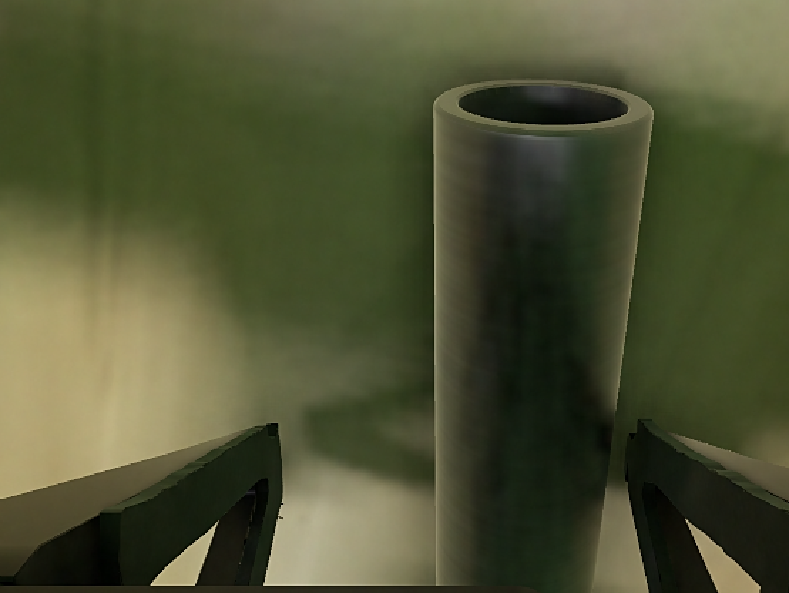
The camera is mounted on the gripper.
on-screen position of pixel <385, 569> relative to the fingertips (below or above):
below
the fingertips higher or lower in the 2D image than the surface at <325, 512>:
higher
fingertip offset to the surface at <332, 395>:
1.0 in left, 0.3 in up, 0.3 in forward
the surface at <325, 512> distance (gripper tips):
1.6 in
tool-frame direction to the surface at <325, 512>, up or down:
down
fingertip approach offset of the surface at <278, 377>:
0.3 in
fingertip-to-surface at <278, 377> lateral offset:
1.4 in left
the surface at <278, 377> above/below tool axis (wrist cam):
0.5 in up
